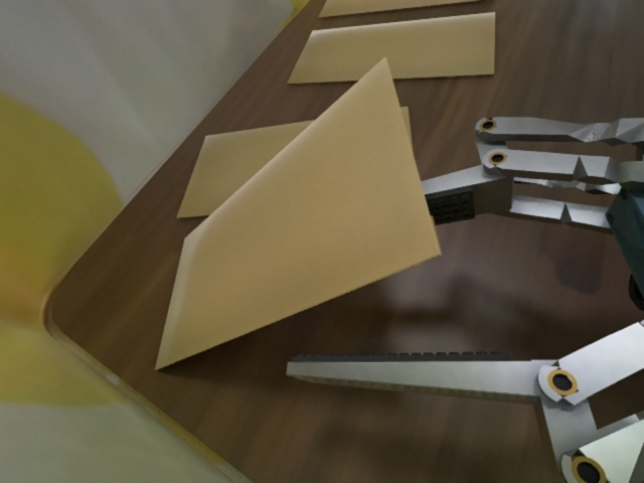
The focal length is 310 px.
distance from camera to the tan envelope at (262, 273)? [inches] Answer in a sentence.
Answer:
The camera is 6.2 in from the tan envelope at (262, 273).
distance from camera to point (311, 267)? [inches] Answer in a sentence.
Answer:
The camera is 5.2 in from point (311, 267).
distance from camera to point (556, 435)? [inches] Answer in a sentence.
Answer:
The camera is 3.1 in from point (556, 435).
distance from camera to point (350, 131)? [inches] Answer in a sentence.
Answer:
The camera is 5.8 in from point (350, 131).
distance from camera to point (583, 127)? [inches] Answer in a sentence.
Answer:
The camera is 4.4 in from point (583, 127).
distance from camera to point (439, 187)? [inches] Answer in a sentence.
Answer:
The camera is 5.0 in from point (439, 187).
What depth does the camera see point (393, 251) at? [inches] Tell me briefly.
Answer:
Roughly 4.1 in from the viewpoint.
